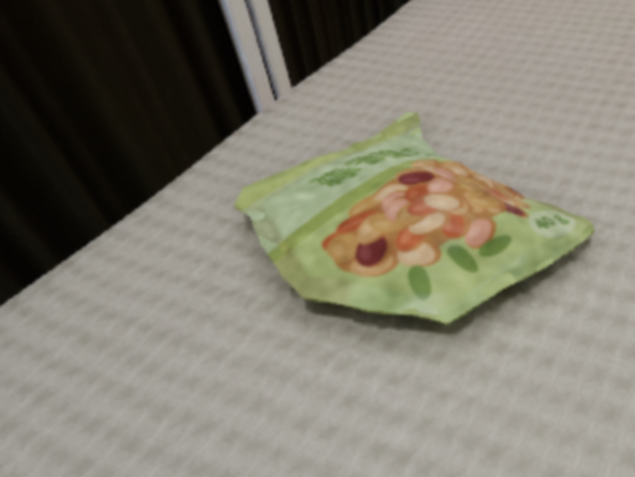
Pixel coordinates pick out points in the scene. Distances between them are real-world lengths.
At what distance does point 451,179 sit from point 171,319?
10.7 cm

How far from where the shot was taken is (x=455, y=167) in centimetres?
19.8

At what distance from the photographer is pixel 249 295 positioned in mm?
196

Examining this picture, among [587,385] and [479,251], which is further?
[479,251]

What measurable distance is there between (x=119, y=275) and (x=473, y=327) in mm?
133

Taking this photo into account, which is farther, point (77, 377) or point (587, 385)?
point (77, 377)

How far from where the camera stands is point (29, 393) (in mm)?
184

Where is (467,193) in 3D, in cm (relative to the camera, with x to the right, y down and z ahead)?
(5.2, -1.5, 18.0)

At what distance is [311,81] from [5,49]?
236 millimetres

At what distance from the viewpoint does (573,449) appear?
4.86 inches

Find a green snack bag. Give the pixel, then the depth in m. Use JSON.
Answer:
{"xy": [469, 241], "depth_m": 0.167}

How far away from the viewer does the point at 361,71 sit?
31.6 centimetres

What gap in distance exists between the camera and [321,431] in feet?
0.482

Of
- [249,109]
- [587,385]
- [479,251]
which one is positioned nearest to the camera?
[587,385]

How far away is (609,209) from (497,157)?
0.183ft

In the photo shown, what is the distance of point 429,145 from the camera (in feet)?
0.806

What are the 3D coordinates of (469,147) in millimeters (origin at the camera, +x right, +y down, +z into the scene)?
(69, -40, 238)

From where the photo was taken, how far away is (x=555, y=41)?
11.90 inches
